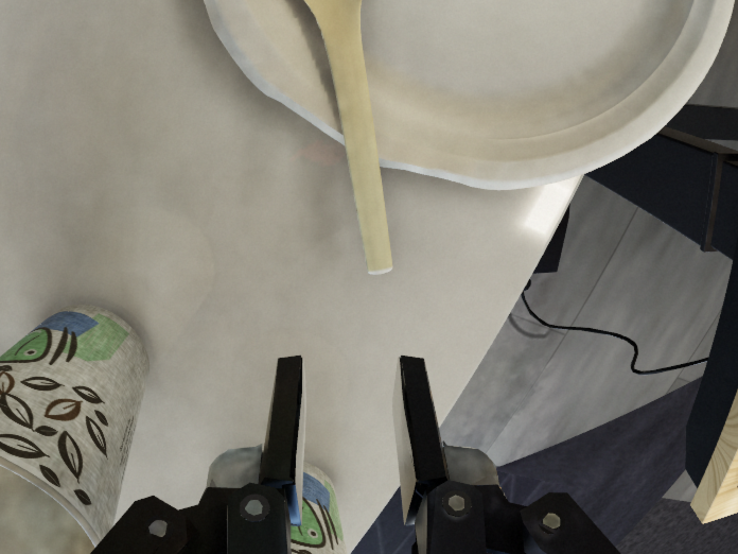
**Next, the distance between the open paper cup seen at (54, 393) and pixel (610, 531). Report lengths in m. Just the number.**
2.025

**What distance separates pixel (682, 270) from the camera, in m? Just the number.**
1.254

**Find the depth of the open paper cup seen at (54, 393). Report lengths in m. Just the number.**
0.161

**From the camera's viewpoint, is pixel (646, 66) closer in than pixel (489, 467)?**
Nope

